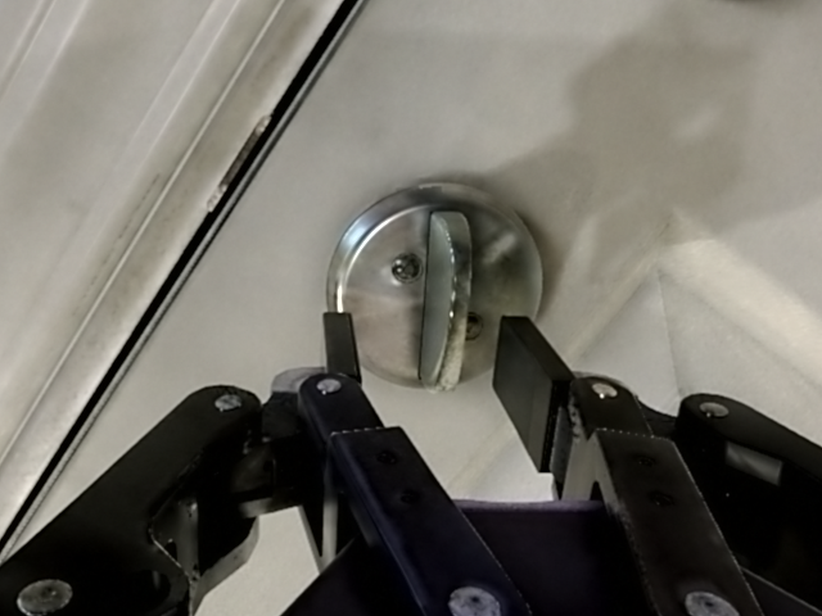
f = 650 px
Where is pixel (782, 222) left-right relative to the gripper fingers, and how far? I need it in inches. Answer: 4.4 in to the right.
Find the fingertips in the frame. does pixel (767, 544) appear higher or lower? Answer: Lower.
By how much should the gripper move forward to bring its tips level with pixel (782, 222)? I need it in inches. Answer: About 1.0 in.
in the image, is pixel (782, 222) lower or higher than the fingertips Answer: Higher.
